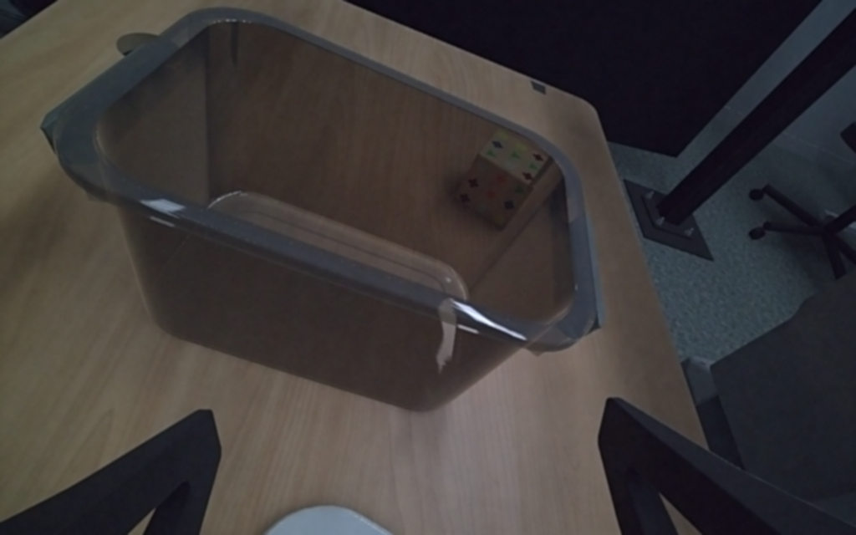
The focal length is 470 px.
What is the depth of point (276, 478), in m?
0.248
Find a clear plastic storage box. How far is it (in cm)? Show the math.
Pixel: (369, 277)
Opposite edges: (57, 105), (589, 333)
Apparent span = sqrt((589 - 57)^2 + (333 - 105)^2) = 579 px
Actual span: about 23.3 cm
Depth = focal length * actual span / apparent span = 470 * 23.3 / 579 = 18.9 cm
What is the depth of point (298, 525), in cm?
22.8
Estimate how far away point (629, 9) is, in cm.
136.4
